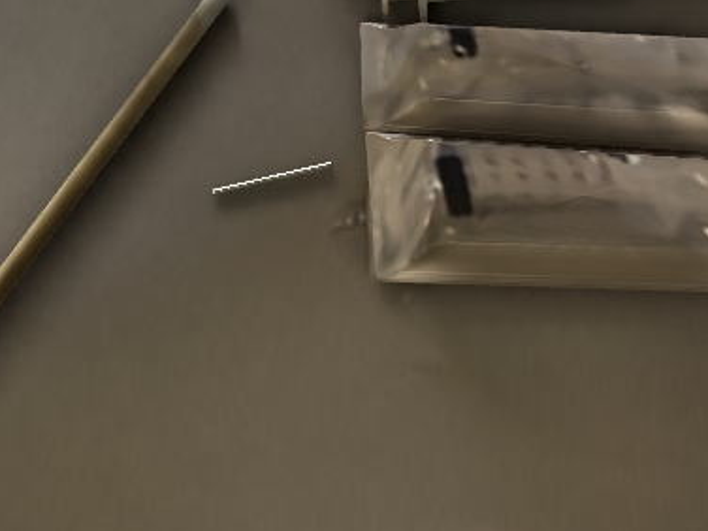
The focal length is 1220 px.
the thin tan stick seen at x=130, y=113 distance from viewpoint: 34.0 centimetres
straight-line distance the thin tan stick seen at x=130, y=113 to the spot at pixel x=296, y=66: 4.9 centimetres
more distant: the spot at pixel x=605, y=466 or the spot at pixel x=285, y=57: The spot at pixel x=285, y=57
the spot at pixel x=296, y=66 or the spot at pixel x=339, y=492 in front: The spot at pixel x=339, y=492
lens-to-spot at pixel x=104, y=206 distance: 33.6 centimetres
distance camera to the spot at pixel x=464, y=413: 30.5 centimetres
the spot at pixel x=409, y=191 z-depth: 32.4 centimetres
